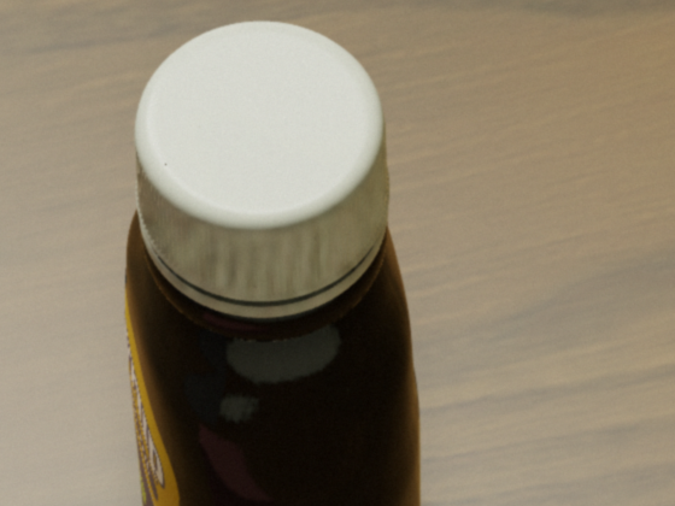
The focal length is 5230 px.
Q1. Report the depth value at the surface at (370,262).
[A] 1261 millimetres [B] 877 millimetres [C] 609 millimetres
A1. [C]

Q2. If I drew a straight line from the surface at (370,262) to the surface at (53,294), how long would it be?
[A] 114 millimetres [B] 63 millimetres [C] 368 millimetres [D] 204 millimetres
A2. [A]

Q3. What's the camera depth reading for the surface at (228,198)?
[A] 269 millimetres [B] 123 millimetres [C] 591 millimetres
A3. [C]

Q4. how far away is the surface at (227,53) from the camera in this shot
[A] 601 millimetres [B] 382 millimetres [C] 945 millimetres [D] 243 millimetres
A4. [A]

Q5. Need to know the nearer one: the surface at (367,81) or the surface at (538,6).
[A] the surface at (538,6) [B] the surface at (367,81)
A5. [B]

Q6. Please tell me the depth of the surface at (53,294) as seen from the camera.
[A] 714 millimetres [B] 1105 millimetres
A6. [A]

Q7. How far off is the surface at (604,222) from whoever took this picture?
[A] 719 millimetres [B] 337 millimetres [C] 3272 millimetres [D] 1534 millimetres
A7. [A]

